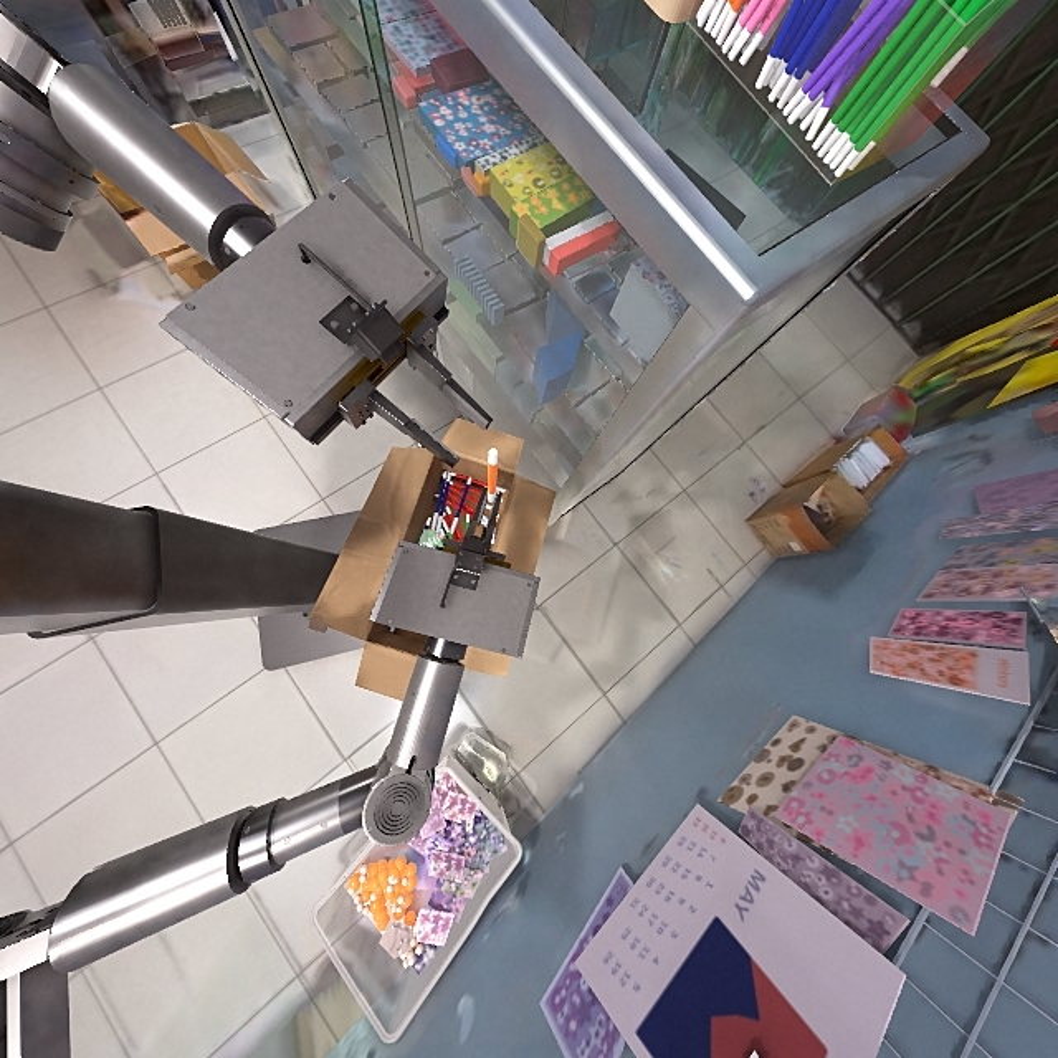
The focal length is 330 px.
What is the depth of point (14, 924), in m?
0.250
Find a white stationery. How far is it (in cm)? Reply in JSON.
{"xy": [860, 476], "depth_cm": 130.7}
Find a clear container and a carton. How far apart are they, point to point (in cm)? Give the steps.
Clear container: at (493, 779), depth ≈ 111.9 cm
Carton: at (837, 513), depth ≈ 133.2 cm
Difference in the image plane ≈ 166.7 cm
Depth difference = 133.2 − 111.9 = 21.3 cm
Straight-line distance = √(difference in the image plane² + depth difference²) = √(166.7² + 21.3²) = 168.1 cm
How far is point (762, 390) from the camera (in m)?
1.570
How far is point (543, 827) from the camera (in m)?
1.073
